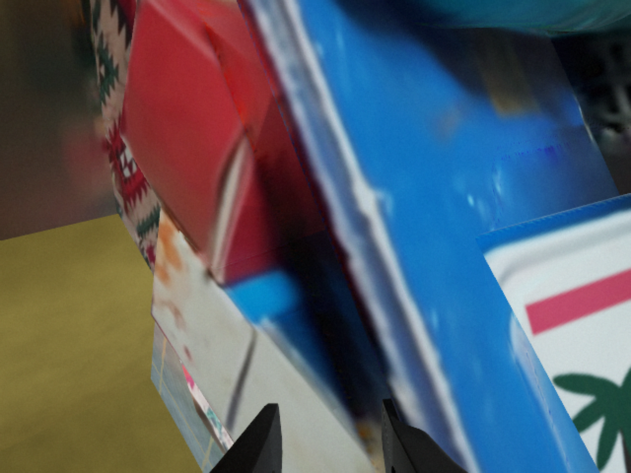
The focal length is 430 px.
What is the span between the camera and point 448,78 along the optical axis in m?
0.119

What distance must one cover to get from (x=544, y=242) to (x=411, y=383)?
5.2 cm

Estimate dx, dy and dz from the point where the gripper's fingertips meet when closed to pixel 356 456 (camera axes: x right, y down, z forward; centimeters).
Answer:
(0.7, 1.1, 0.4)

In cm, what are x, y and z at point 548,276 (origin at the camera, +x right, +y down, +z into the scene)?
(5.8, 1.0, 10.7)

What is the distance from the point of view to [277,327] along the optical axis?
134 millimetres

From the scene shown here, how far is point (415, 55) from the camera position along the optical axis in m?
0.111

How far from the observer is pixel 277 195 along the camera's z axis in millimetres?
137

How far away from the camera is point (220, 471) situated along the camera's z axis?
0.073 m

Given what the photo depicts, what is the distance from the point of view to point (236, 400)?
0.526ft

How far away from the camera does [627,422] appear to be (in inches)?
4.36

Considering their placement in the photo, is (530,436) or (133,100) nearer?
(530,436)

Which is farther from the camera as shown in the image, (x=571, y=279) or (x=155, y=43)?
(x=155, y=43)

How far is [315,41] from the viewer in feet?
0.280

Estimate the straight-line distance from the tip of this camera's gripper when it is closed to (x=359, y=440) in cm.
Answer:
1.1

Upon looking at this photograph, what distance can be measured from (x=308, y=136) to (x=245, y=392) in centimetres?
10.1

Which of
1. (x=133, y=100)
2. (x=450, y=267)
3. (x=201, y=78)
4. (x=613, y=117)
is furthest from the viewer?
(x=613, y=117)

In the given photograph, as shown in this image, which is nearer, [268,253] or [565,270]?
[565,270]

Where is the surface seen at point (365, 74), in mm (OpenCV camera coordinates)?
(11, -35, 93)

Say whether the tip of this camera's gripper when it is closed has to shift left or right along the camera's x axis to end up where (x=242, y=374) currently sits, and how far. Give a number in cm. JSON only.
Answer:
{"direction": "left", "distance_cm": 3.0}

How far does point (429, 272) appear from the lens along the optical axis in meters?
0.087

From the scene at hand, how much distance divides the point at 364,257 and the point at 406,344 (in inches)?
0.73

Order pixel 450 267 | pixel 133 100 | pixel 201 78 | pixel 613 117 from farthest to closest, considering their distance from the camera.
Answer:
pixel 613 117 → pixel 133 100 → pixel 201 78 → pixel 450 267

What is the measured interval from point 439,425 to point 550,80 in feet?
0.533

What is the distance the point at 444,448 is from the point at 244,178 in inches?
3.20

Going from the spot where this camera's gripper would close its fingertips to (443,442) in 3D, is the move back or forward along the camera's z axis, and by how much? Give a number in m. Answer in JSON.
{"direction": "back", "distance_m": 0.026}

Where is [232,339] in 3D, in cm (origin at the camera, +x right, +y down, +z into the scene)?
(-2.9, 3.6, 14.9)

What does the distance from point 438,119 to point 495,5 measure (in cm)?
3.1
